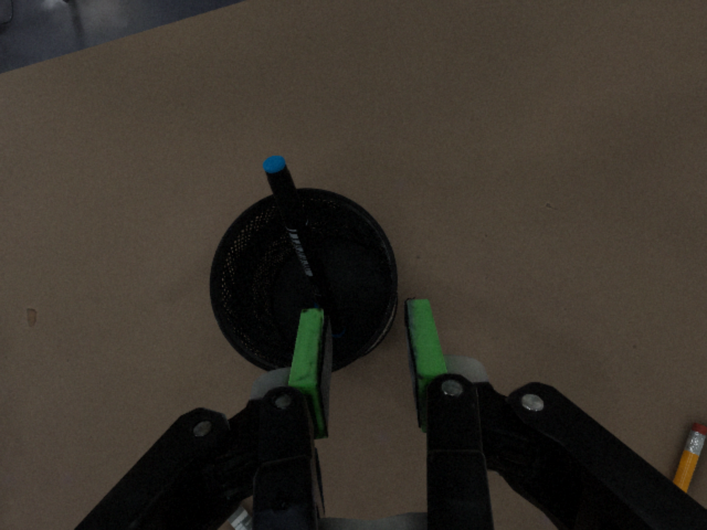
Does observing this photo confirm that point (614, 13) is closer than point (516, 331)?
No

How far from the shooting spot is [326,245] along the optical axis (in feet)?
0.969

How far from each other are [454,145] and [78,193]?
263mm

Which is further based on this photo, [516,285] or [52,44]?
[52,44]

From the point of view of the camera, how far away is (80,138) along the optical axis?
1.074 feet

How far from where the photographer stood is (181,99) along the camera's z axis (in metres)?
0.324

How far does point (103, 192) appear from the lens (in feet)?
1.047

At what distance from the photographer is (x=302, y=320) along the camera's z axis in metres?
0.148

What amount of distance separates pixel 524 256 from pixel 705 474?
156 millimetres

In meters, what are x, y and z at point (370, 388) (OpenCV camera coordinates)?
(0.011, 0.076, 0.281)

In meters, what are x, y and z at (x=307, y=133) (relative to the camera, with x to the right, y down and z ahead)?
(-0.031, -0.090, 0.311)

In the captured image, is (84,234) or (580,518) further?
(84,234)

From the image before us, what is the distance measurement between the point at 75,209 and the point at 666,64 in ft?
1.341

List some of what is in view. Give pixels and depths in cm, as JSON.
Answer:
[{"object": "dark pen", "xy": [289, 201], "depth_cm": 19.0}, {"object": "pencil", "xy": [685, 470], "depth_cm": 25.2}]

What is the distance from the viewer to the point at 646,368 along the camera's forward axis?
0.268m

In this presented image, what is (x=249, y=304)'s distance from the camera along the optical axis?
0.245m

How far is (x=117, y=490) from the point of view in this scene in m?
0.098

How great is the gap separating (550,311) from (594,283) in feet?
0.106
